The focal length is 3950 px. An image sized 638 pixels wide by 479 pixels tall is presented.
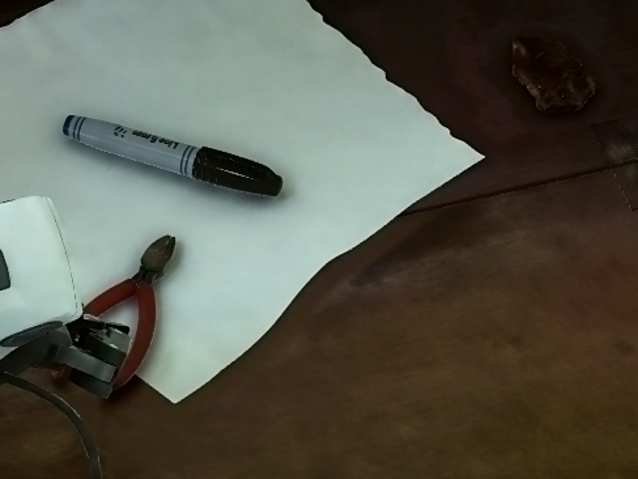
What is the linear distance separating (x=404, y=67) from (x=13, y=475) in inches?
14.97

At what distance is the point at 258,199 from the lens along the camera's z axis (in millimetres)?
2297

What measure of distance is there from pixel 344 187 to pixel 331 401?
159mm

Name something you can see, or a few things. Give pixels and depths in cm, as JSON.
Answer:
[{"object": "pen", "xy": [111, 135], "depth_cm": 231.1}]

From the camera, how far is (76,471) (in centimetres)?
216.7

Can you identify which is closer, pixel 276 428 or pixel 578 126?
pixel 276 428

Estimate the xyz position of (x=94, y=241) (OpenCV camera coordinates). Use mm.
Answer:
(-129, 1, 2276)

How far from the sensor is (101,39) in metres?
2.387

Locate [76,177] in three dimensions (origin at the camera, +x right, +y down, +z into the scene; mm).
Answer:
(-142, -36, 2311)

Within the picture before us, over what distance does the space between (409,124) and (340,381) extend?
0.200m

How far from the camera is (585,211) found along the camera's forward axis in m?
2.291

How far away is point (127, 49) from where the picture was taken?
238.2 centimetres

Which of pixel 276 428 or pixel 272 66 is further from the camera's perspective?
pixel 272 66

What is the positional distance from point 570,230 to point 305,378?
188 mm

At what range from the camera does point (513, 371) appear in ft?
7.260

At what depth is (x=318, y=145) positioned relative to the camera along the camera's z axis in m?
2.326

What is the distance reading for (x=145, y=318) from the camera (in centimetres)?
222.4
